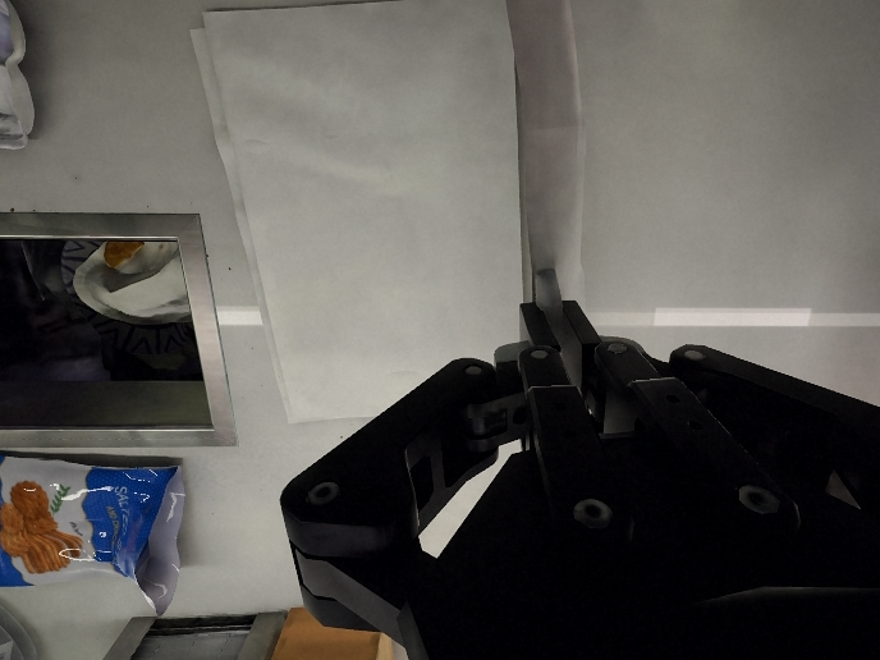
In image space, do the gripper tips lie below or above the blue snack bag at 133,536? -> above
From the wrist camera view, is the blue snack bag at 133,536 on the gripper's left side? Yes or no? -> yes
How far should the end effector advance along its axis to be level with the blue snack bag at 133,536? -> 13.4cm
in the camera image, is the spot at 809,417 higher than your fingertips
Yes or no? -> no
